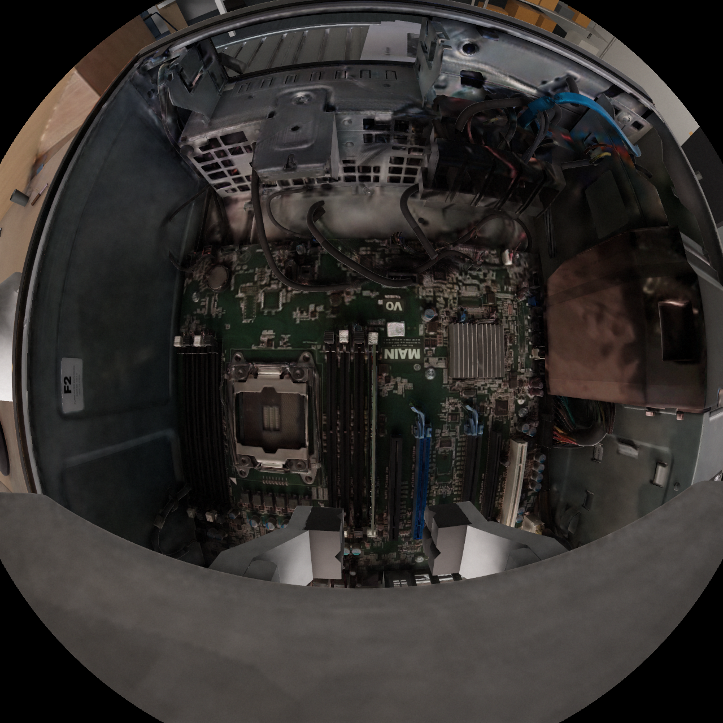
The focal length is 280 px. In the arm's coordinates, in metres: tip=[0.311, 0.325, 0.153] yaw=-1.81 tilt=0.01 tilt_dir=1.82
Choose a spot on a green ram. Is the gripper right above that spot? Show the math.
Green ram: at (373, 433)
Going straight down, the gripper lands at: (373, 449)
Error right in the image ≈ -0.001 m
Error up in the image ≈ 0.011 m
Image right, in the arm's axes = (cos(yaw), sin(yaw)) = (cos(-1.81), sin(-1.81)) = (-0.237, -0.972)
Image up, in the arm's axes = (-sin(yaw), cos(yaw)) = (0.972, -0.237)
Move = error right × image right + error up × image up = -0.001 × (-0.237, -0.972) + 0.011 × (0.972, -0.237) = (0.011, -0.002) m
Target = tip + move = (0.311, 0.325) + (0.011, -0.002) = (0.322, 0.323) m
Distance to move = √(0.011² + (-0.002)²) = 0.011 m
Lined up (within 0.02 m)? 0.011 < 0.02, so yes
